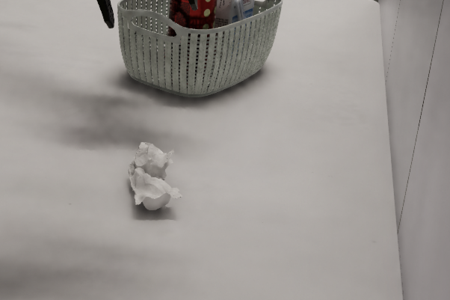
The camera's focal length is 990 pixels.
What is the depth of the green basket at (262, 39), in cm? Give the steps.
Actual size ≈ 20.7 cm
Edges: (120, 45), (276, 32)
Size in pixels = √((276 − 120)² + (45 − 32)²) = 157 px
Depth = focal length × actual size ÷ size in pixels = 990 × 20.7 ÷ 157 = 130.5 cm
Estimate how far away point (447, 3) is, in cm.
83.3
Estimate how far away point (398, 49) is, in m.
1.208
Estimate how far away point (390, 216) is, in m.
0.989
